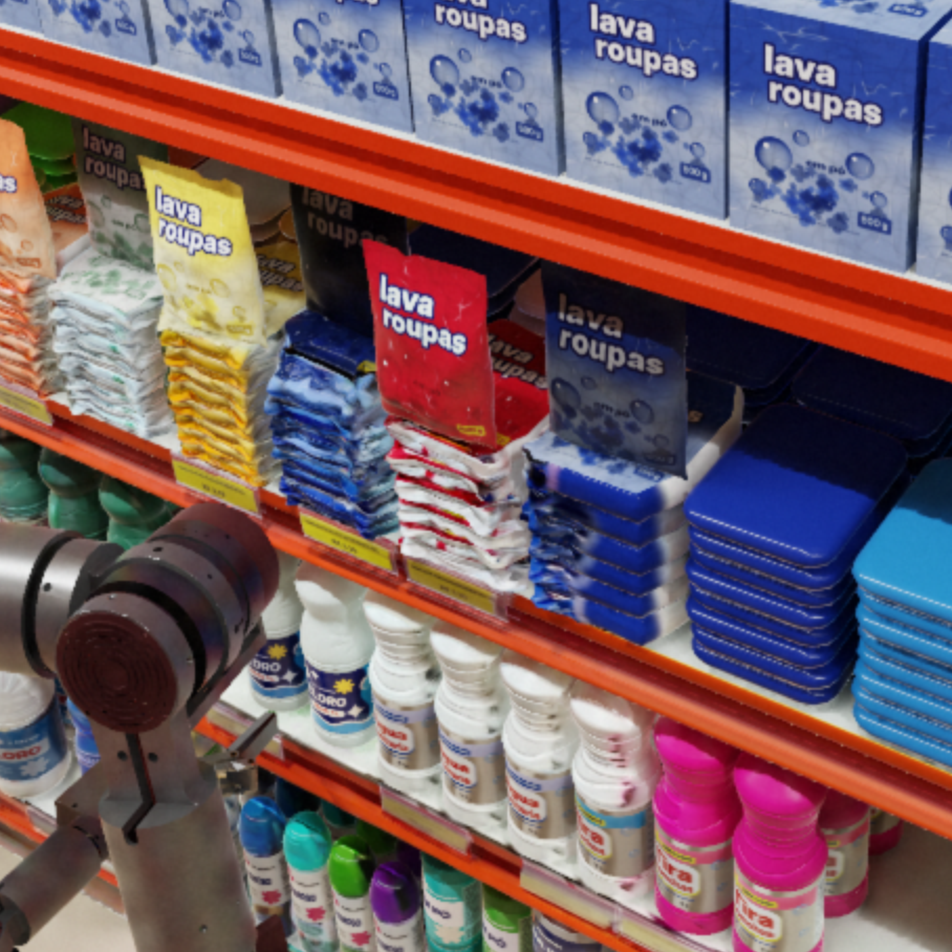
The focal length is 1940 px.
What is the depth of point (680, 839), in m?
1.69
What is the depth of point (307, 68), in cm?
152.8
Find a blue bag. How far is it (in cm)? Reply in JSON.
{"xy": [604, 577], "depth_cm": 157.5}
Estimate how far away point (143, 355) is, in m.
1.85
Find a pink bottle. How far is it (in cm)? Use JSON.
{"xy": [764, 940], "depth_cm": 167.5}
